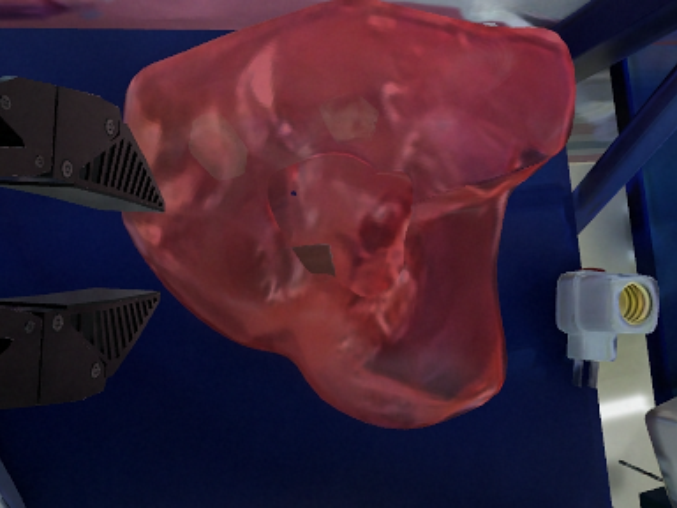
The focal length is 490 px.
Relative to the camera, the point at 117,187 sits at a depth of 16.1 cm.
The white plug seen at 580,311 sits 31.6 cm from the camera.
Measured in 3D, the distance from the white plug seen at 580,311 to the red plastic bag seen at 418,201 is 13.7 cm.
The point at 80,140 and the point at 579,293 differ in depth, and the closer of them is the point at 80,140.
